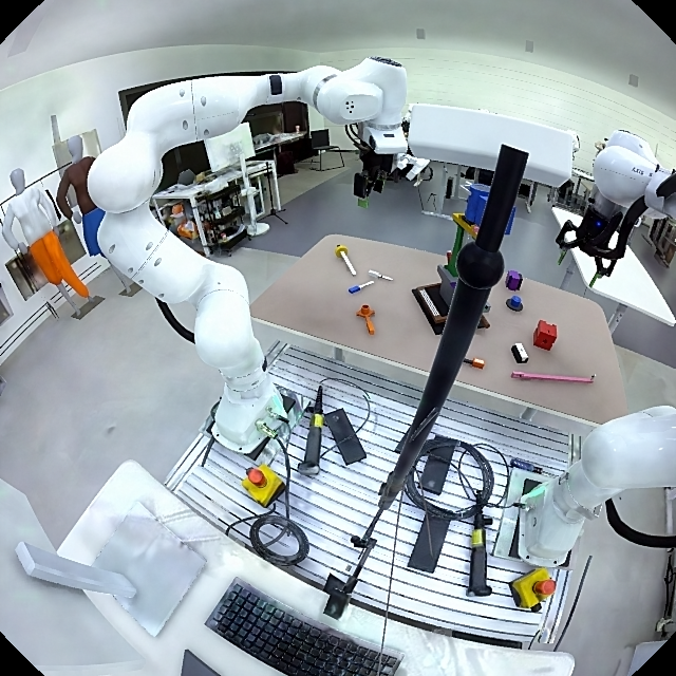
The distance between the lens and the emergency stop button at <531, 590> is 15.6 in.
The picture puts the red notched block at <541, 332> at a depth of 28.8 in.
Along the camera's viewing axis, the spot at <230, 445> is 28.6 in out.
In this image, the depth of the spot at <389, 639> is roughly 14.5 in.
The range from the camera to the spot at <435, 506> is 23.6 in.
